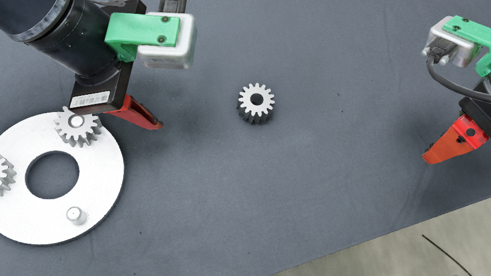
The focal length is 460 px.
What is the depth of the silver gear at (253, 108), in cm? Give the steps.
Physical size ~ 4.3 cm
Edge pixels: (249, 123), (260, 87)
Size in the image = sqrt((260 - 249)**2 + (123 - 87)**2) = 38 px
Distance from the camera = focal length * physical size / size in the image = 460 * 4.3 / 38 = 52.1 cm
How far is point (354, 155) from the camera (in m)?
0.553
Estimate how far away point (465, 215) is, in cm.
152.7
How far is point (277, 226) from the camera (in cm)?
50.2
